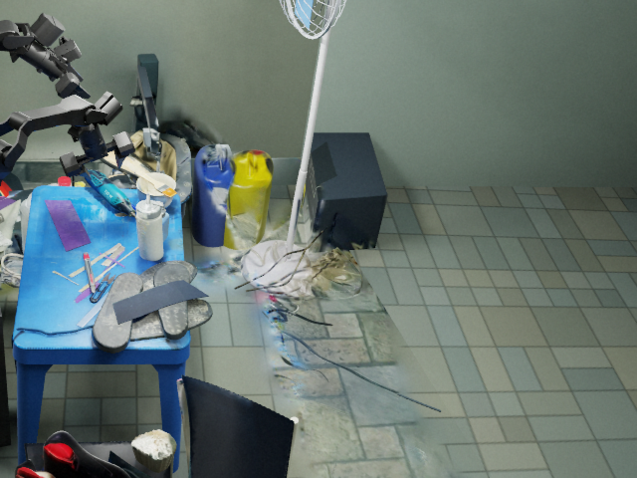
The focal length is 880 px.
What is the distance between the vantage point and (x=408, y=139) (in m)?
3.523

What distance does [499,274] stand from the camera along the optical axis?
3.316 meters

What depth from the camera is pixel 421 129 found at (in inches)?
138.01

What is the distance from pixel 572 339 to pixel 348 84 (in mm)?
1229

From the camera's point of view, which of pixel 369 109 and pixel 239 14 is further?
pixel 369 109

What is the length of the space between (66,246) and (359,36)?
4.617 ft

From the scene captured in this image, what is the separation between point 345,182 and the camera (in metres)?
3.170

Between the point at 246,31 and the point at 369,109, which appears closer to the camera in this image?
the point at 246,31

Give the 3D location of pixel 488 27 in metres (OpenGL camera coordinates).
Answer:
(0.629, 0.784, -3.268)

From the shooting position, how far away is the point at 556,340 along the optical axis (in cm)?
308.1

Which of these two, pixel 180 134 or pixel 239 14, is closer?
pixel 239 14

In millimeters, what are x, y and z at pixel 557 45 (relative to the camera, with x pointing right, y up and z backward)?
(920, 744, -3389)

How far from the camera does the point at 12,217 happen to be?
2.949 meters

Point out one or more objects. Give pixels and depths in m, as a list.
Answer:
- dark rectangular sheet (134, 302): 2.142 m
- dark grey shoe sole (176, 315): 2.136 m

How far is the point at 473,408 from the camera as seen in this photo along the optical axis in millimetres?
2759

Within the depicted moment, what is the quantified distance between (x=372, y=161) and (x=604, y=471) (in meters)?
1.352

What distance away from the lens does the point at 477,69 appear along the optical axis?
337.8cm

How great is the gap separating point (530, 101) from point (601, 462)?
149.9 cm
